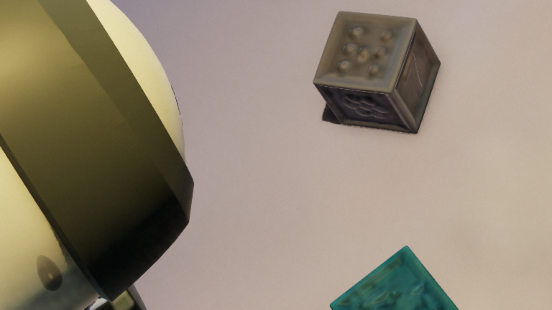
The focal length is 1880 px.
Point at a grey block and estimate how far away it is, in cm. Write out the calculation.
Position in the image: (387, 91)
Edge pixels: (369, 127), (384, 15)
Size in the image = √((384 - 369)² + (127 - 15)²) = 113 px
Actual size ≈ 7.5 cm
Distance = focal length · actual size / size in the image = 1880 · 7.5 / 113 = 124.8 cm
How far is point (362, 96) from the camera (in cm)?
117.0
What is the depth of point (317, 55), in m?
1.251
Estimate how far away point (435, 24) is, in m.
1.227
